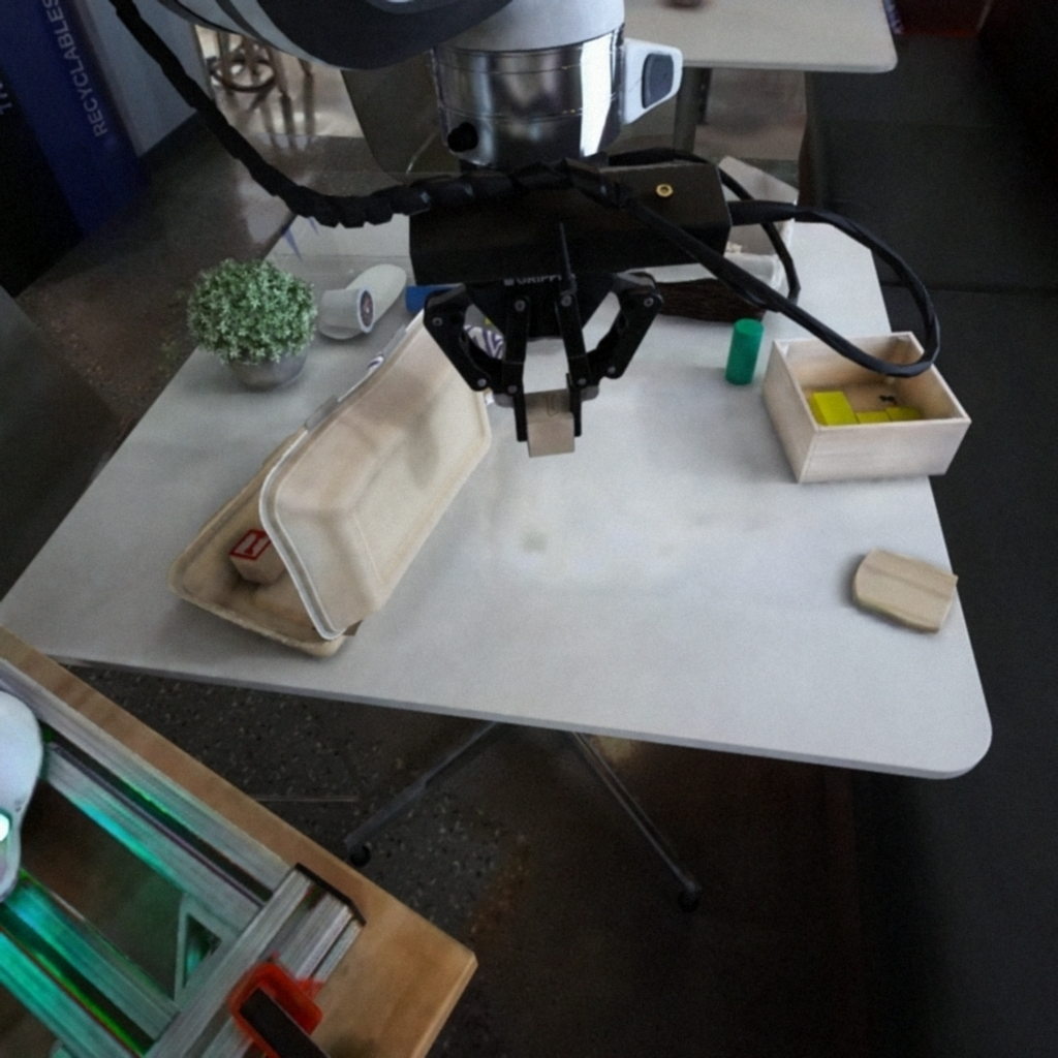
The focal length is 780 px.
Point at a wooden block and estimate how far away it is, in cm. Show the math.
Position in the image: (559, 425)
Opposite edges: (545, 390), (553, 454)
Apparent span = √((553 - 545)² + (454 - 390)²) = 64 px
True span ≈ 4.1 cm
Distance from the camera = focal length · true span / apparent span = 780 · 4.1 / 64 = 50.0 cm
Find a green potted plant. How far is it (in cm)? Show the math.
Position in the image: (240, 312)
Opposite edges: (193, 292), (308, 348)
Apparent span = √((308 - 193)² + (348 - 292)²) = 128 px
True span ≈ 12.3 cm
Distance from the camera = focal length · true span / apparent span = 780 · 12.3 / 128 = 75.0 cm
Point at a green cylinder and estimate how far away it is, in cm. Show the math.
Position in the image: (745, 332)
Opposite edges: (737, 385), (750, 319)
Apparent span = √((750 - 737)² + (385 - 319)²) = 67 px
True span ≈ 6.6 cm
Distance from the camera = focal length · true span / apparent span = 780 · 6.6 / 67 = 76.8 cm
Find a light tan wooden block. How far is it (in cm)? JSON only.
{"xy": [882, 577], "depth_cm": 61.1}
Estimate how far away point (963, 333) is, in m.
1.272
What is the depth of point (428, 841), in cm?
122.0
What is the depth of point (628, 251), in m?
0.323
